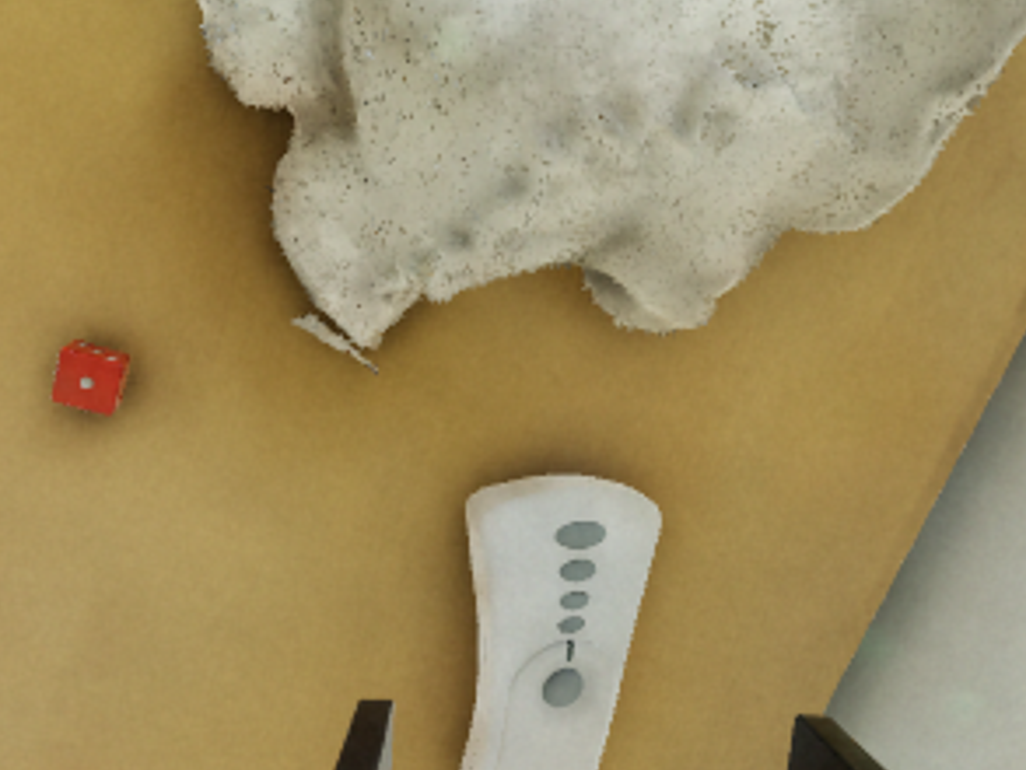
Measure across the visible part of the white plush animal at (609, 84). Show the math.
Physical size ≈ 16.8 cm
Endpoints: (227, 84), (994, 84)
Size in the image = 994 - 227 = 767 px
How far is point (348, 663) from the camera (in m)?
0.25
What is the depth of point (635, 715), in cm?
29.7
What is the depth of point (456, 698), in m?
0.27
